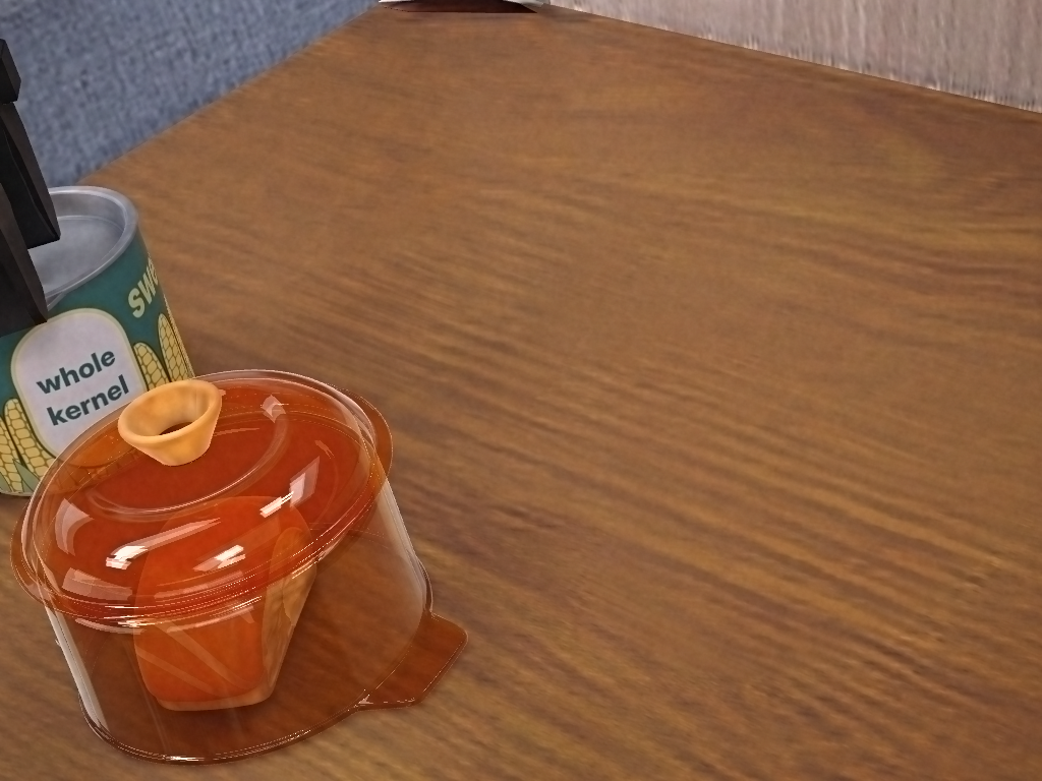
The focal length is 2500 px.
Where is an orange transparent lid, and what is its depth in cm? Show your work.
Location: (253, 473)
Endpoints: (19, 583), (373, 406)
Span in pixels = sqrt((373 - 19)^2 + (583 - 406)^2) = 396 px
Physical span: about 8.7 cm
Depth = focal length * physical span / span in pixels = 2500 * 8.7 / 396 = 54.9 cm
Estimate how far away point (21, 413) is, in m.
0.638
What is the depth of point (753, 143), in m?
0.720
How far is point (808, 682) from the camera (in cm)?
51.5
